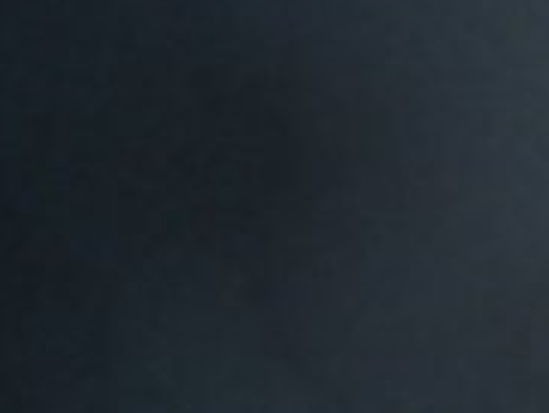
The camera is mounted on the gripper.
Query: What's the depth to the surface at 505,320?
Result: Around 17.2 centimetres
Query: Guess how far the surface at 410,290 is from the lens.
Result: Around 16.8 centimetres
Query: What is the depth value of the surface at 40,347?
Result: Around 16.4 centimetres
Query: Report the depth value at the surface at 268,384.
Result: Around 17.1 centimetres
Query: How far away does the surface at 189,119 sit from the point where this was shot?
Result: Around 15.4 centimetres
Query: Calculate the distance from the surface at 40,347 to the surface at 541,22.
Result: Around 5.7 centimetres
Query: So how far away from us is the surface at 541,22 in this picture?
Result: Around 15.6 centimetres
